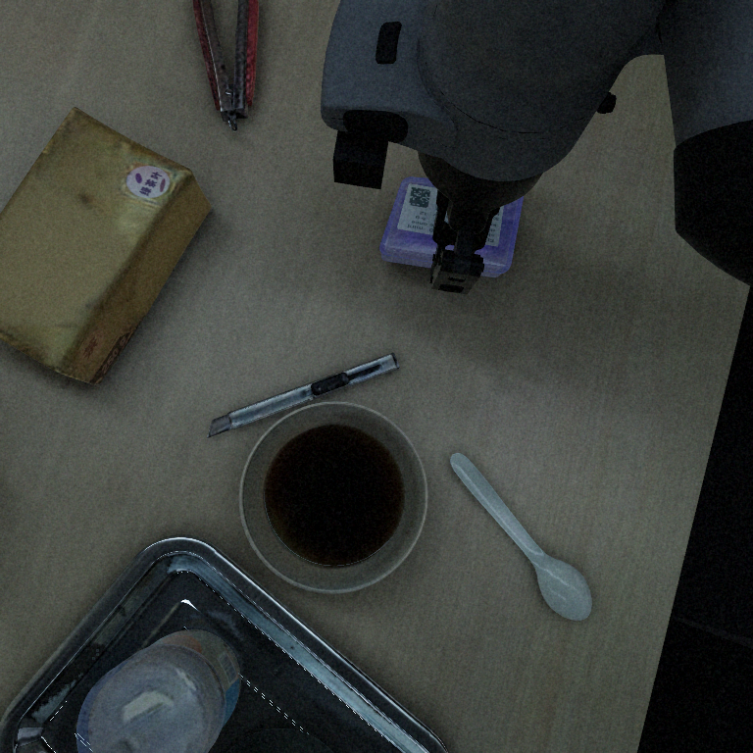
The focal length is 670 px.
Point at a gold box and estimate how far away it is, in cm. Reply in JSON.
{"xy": [62, 260], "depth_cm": 43.3}
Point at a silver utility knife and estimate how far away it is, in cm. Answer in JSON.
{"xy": [286, 401], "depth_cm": 48.7}
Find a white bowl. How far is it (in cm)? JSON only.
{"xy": [359, 500], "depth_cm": 46.1}
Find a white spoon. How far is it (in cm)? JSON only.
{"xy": [565, 598], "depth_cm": 46.4}
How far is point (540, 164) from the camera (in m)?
0.319
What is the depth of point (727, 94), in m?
0.216
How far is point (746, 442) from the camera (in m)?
1.022
